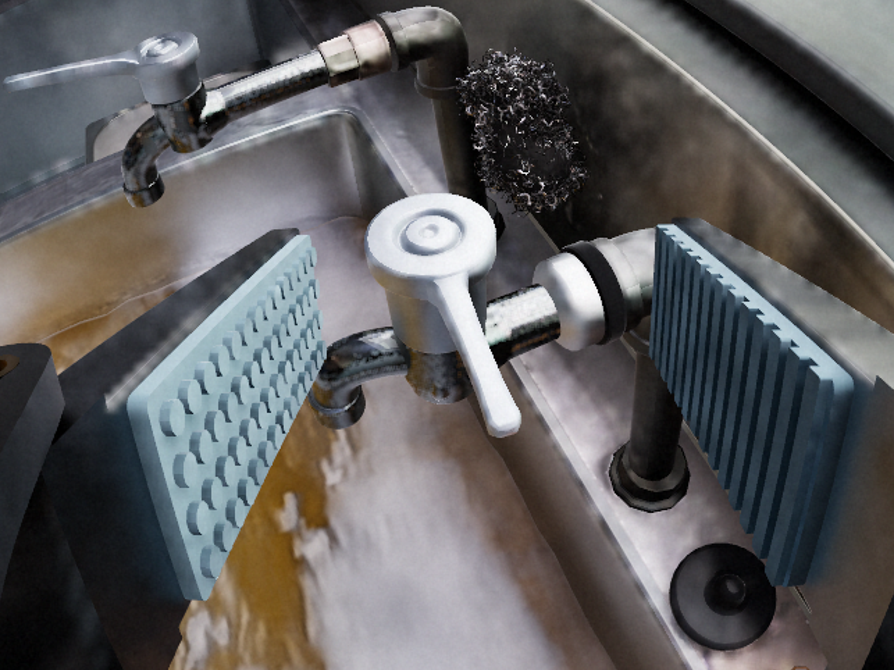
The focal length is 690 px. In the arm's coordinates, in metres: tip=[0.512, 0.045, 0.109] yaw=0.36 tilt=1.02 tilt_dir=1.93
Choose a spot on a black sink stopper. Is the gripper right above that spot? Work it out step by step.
Black sink stopper: pixel (725, 602)
Where the gripper would land: (488, 356)
Gap right in the image ≈ 0.092 m
Gap up in the image ≈ -0.006 m
Image right, in the arm's axes = (cos(yaw), sin(yaw)) = (cos(0.36), sin(0.36)) = (0.936, 0.352)
Image up, in the arm's axes = (-sin(yaw), cos(yaw)) = (-0.352, 0.936)
Move = gap right × image right + gap up × image up = 0.092 × (0.936, 0.352) + (-0.006) × (-0.352, 0.936) = (0.088, 0.027) m
Goal = tip + move = (0.512, 0.045) + (0.088, 0.027) = (0.600, 0.072) m
Distance to move = √(0.088² + 0.027²) = 0.092 m
Lined up (within 0.02 m)? 0.092 ≥ 0.02, so no
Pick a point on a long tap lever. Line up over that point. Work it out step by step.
Long tap lever: pixel (166, 68)
Where the gripper would land: (488, 356)
Gap right in the image ≈ -0.115 m
Gap up in the image ≈ 0.145 m
Image right, in the arm's axes = (cos(yaw), sin(yaw)) = (cos(0.36), sin(0.36)) = (0.936, 0.352)
Image up, in the arm's axes = (-sin(yaw), cos(yaw)) = (-0.352, 0.936)
Move = gap right × image right + gap up × image up = -0.115 × (0.936, 0.352) + 0.145 × (-0.352, 0.936) = (-0.159, 0.095) m
Goal = tip + move = (0.512, 0.045) + (-0.159, 0.095) = (0.353, 0.140) m
Distance to move = √((-0.159)² + 0.095²) = 0.185 m
Already lined up (within 0.02 m)? 0.185 ≥ 0.02, so no
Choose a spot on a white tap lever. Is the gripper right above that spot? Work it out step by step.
White tap lever: pixel (431, 295)
Where the gripper would land: (488, 356)
Gap right in the image ≈ -0.012 m
Gap up in the image ≈ 0.019 m
Image right, in the arm's axes = (cos(yaw), sin(yaw)) = (cos(0.36), sin(0.36)) = (0.936, 0.352)
Image up, in the arm's axes = (-sin(yaw), cos(yaw)) = (-0.352, 0.936)
Move = gap right × image right + gap up × image up = -0.012 × (0.936, 0.352) + 0.019 × (-0.352, 0.936) = (-0.018, 0.014) m
Goal = tip + move = (0.512, 0.045) + (-0.018, 0.014) = (0.494, 0.059) m
Distance to move = √((-0.018)² + 0.014²) = 0.023 m
Lined up (within 0.02 m)? 0.023 ≥ 0.02, so no
